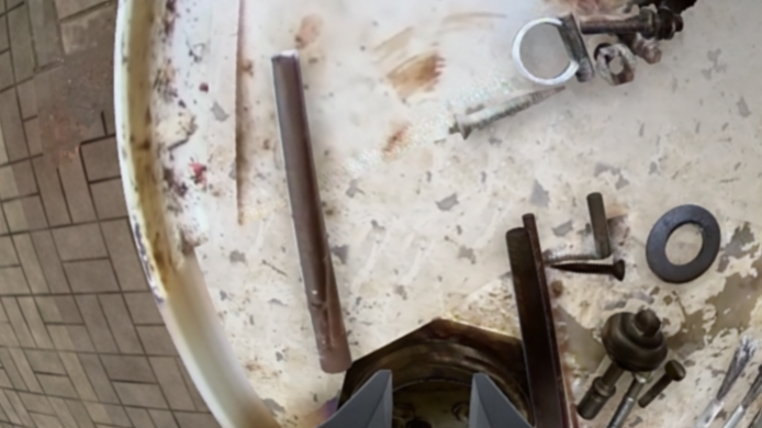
Report the horizontal and vertical correction that brings the gripper in line with the hose clamp near (572, 31). Give it in cm.
Answer:
Right 3.7 centimeters and up 8.5 centimeters.
State the gripper-frame displacement from the fingertips to the dark steel washer near (706, 220). Give it in cm.
Answer:
Right 9.2 centimeters, up 2.9 centimeters and forward 4.8 centimeters.
What is the thin reddish-brown tube near (309, 223)'s position relative to the fingertips, in the tool frame? Give it in cm.
Answer:
Left 3.9 centimeters, up 2.8 centimeters and forward 4.2 centimeters.
